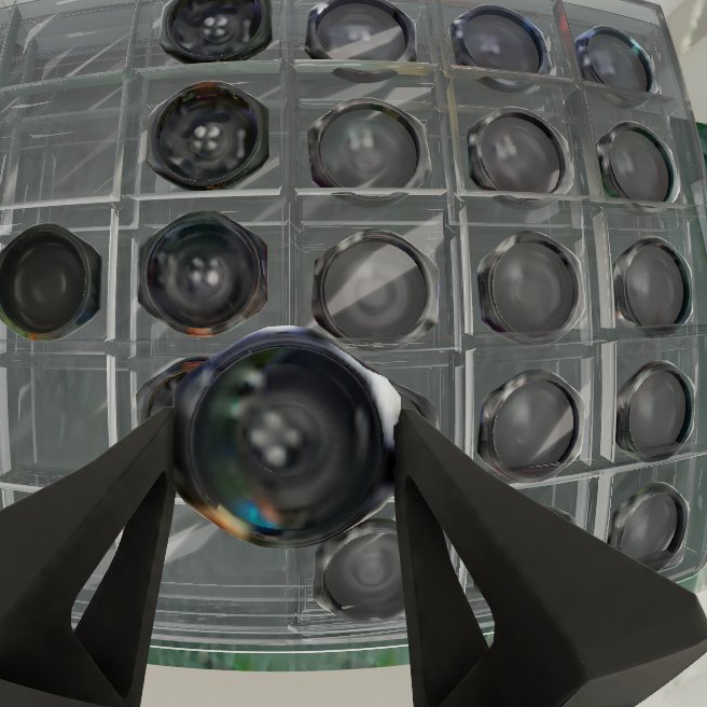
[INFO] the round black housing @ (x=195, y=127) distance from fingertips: 151mm.
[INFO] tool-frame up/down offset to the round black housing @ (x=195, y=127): Up 44mm.
